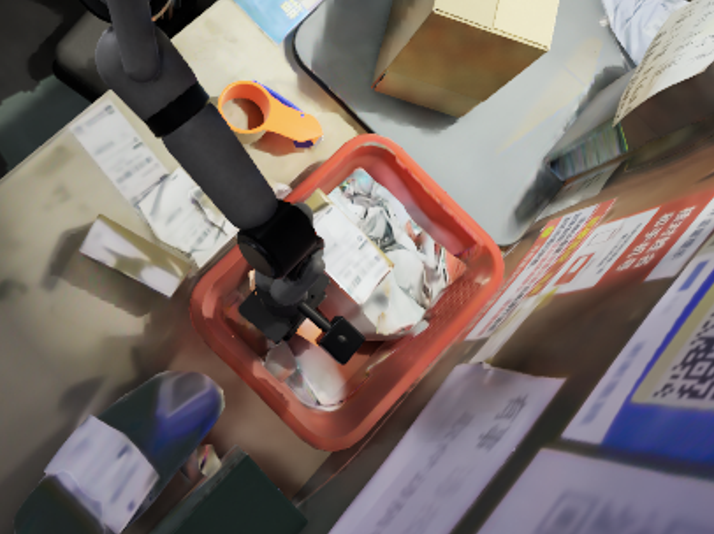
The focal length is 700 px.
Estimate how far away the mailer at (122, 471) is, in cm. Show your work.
Physical size ~ 13.0 cm
Edges: (87, 418), (147, 507)
Apparent size = sqrt((147 - 87)**2 + (507 - 418)**2) = 107 px
Depth = focal length * physical size / apparent size = 700 * 13.0 / 107 = 85.0 cm
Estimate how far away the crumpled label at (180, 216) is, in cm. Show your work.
Physical size ~ 12.7 cm
Edges: (155, 188), (214, 252)
Apparent size = sqrt((214 - 155)**2 + (252 - 188)**2) = 87 px
Depth = focal length * physical size / apparent size = 700 * 12.7 / 87 = 102.2 cm
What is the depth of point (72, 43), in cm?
160.6
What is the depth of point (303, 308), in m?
0.809
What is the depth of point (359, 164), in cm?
103.8
